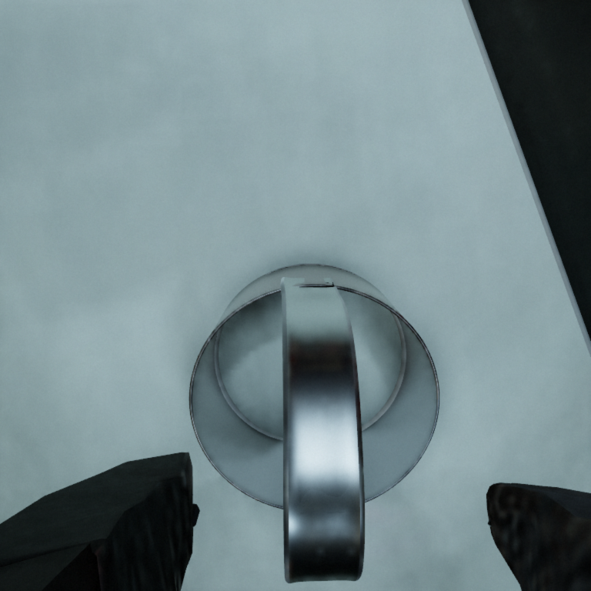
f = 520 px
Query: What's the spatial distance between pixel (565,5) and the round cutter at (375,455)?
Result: 0.129 metres
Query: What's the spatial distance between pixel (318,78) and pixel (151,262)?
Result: 0.067 metres
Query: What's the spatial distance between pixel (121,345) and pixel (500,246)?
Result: 0.111 metres
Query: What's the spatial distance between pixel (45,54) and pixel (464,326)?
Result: 0.135 metres
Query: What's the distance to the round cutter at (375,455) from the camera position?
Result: 0.137 metres
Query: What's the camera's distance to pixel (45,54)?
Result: 0.135 metres
